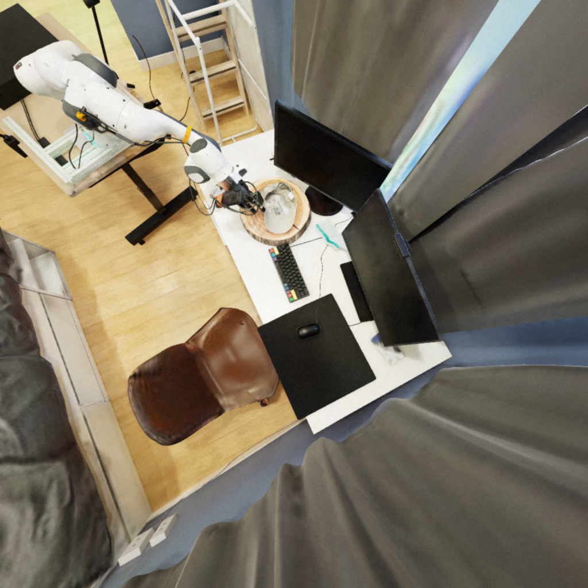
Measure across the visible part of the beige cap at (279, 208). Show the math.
Physical size ≈ 25.3 cm
Endpoints: (276, 182), (283, 233)
Size in the image = sqrt((283 - 276)^2 + (233 - 182)^2) = 51 px
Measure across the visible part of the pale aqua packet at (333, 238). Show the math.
Physical size ≈ 17.8 cm
Endpoints: (321, 221), (341, 250)
Size in the image = sqrt((341 - 321)^2 + (250 - 221)^2) = 35 px
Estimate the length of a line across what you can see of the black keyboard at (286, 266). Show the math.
Physical size ≈ 28.6 cm
Endpoints: (278, 245), (300, 299)
Size in the image = sqrt((300 - 278)^2 + (299 - 245)^2) = 58 px
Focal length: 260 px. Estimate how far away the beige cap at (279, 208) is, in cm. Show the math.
Distance = focal length * physical size / size in the image = 260 * 25.3 / 51 = 129.0 cm
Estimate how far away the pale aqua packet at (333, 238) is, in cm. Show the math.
Distance = focal length * physical size / size in the image = 260 * 17.8 / 35 = 132.2 cm
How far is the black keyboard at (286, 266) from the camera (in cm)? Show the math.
Distance = focal length * physical size / size in the image = 260 * 28.6 / 58 = 128.2 cm
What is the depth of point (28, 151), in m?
1.303
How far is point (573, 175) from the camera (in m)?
0.485
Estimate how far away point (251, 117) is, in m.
2.316
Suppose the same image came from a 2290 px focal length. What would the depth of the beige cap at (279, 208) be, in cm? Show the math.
Distance = focal length * physical size / size in the image = 2290 * 25.3 / 51 = 1136.0 cm
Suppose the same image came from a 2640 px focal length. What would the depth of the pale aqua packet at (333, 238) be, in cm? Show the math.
Distance = focal length * physical size / size in the image = 2640 * 17.8 / 35 = 1342.6 cm
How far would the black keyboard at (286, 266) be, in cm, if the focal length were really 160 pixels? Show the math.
Distance = focal length * physical size / size in the image = 160 * 28.6 / 58 = 78.9 cm
